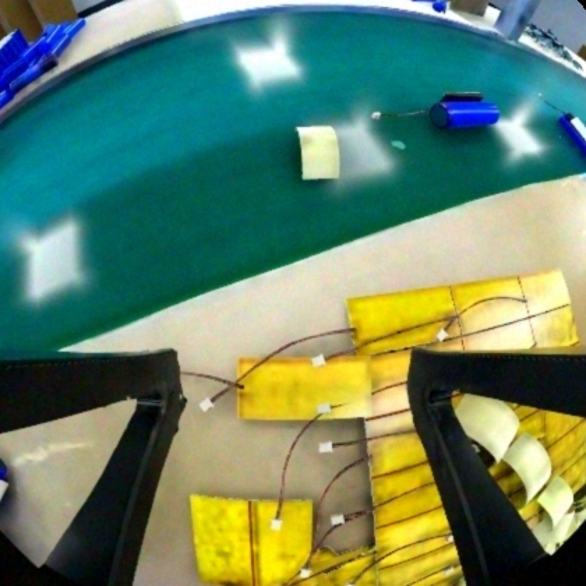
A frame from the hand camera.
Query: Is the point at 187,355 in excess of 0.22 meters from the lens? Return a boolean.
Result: false
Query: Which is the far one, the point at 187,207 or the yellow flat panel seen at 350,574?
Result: the point at 187,207
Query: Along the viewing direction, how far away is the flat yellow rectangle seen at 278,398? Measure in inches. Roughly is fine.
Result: 4 inches
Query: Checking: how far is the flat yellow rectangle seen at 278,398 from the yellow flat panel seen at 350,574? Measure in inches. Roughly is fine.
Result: 3 inches
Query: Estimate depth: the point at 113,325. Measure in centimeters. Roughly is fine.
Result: 11 centimeters
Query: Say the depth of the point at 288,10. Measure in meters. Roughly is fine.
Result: 0.20 meters
